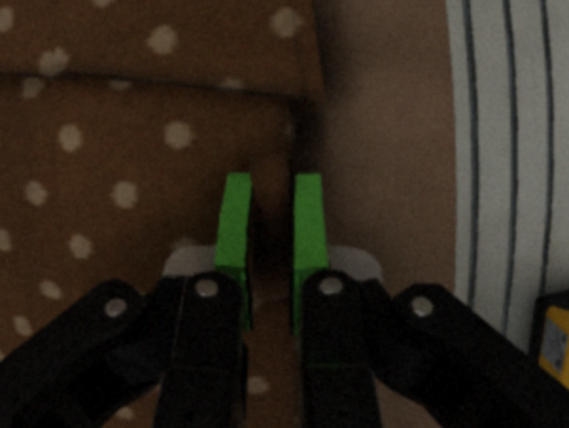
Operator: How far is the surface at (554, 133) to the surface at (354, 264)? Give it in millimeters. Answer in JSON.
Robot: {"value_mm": 250}
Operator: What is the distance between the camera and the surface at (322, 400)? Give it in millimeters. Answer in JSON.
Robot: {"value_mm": 69}
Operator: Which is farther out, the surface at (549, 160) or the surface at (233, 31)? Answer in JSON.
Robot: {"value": "surface at (549, 160)"}
